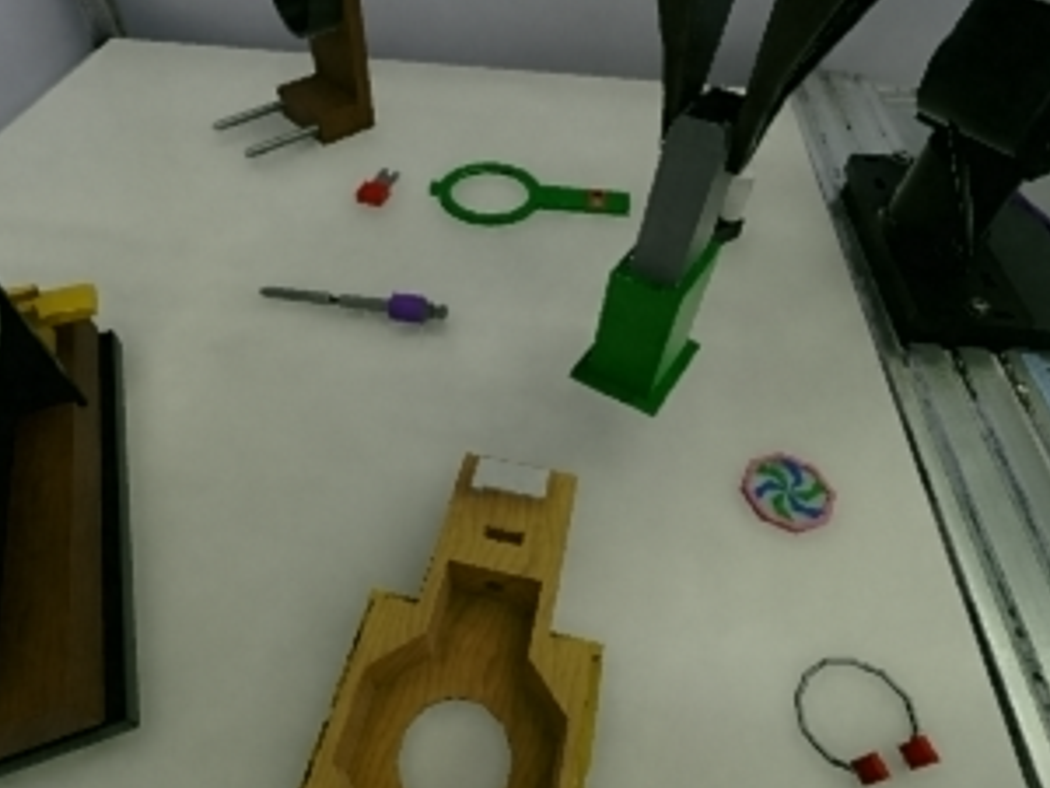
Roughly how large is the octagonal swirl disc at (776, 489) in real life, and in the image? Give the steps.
Real span ≈ 4.8 cm
Edge pixels: (742, 478), (832, 508)
Apparent span = √((832 − 742)² + (508 − 478)²) = 95 px
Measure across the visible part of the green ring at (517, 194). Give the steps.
Real span ≈ 16.0 cm
Edge pixels: (430, 194), (630, 194)
Apparent span = 630 − 430 = 200 px
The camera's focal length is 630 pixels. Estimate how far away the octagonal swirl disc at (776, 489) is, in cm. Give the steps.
Distance from the camera = focal length × real span / apparent span = 630 × 4.8 / 95 = 31.8 cm
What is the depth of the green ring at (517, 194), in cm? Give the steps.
Distance from the camera = focal length × real span / apparent span = 630 × 16.0 / 200 = 50.4 cm
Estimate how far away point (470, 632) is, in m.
0.29
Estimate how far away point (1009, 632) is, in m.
0.30
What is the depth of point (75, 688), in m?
0.23
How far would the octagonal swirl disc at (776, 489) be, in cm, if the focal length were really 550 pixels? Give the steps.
Distance from the camera = focal length × real span / apparent span = 550 × 4.8 / 95 = 27.8 cm
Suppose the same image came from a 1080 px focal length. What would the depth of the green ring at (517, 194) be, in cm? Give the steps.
Distance from the camera = focal length × real span / apparent span = 1080 × 16.0 / 200 = 86.4 cm
